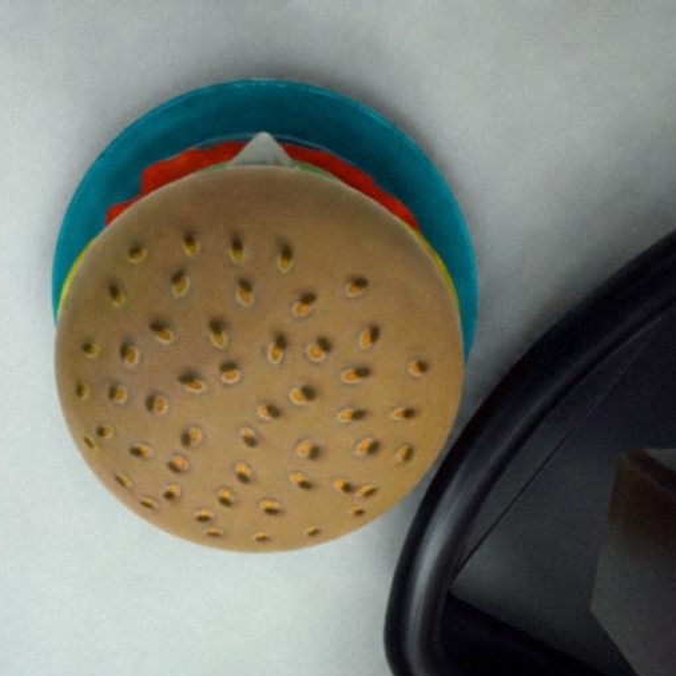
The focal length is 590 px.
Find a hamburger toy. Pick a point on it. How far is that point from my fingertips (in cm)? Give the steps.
Where the fingertips would meet: at (230, 471), depth ≈ 7.8 cm
Hamburger toy: at (337, 341), depth ≈ 8.0 cm
Forward = object depth − fingertip depth = 8.0 − 7.8 = 0.2 cm
Right of the fingertips ≈ 1.4 cm
Down from the fingertips ≈ -1.7 cm
Straight-line distance = √(forward² + right² + down²) = √(0.2² + 1.4² + (-1.7)²) = 2.2 cm
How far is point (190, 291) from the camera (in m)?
0.079
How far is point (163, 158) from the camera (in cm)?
13.1
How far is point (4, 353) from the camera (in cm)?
15.1
